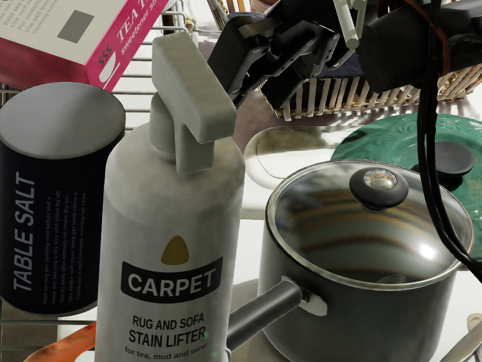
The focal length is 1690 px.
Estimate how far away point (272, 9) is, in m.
1.13
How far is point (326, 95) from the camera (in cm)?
185.3
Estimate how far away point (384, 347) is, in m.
1.51
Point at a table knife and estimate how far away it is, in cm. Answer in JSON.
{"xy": [474, 341], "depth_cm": 159.7}
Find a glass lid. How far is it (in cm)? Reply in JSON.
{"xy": [340, 236], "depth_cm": 149.5}
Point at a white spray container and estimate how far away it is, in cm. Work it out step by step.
Location: (149, 233)
Edge pixels: (101, 227), (238, 235)
Size in pixels = sqrt((238 - 101)**2 + (235 - 227)**2) = 137 px
Actual size ~ 7.8 cm
Depth = focal length * actual size / size in pixels = 1690 * 7.8 / 137 = 96.2 cm
